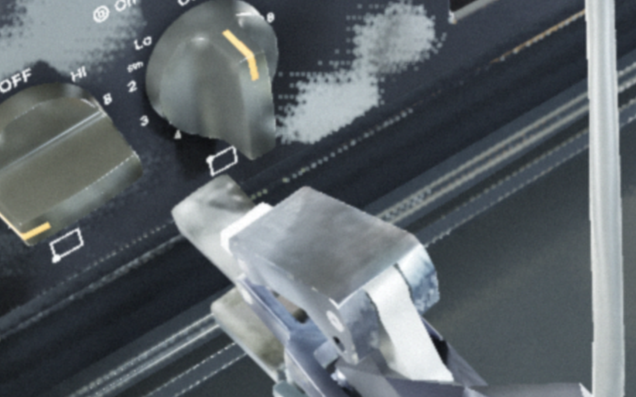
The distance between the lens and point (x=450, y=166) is 72 centimetres.
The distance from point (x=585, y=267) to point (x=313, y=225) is 42 centimetres.
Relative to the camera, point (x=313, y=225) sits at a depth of 33 centimetres.
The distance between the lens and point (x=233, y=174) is 54 centimetres.
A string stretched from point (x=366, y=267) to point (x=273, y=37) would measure 21 centimetres.
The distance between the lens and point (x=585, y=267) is 71 centimetres.
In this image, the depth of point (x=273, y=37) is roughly 49 centimetres.
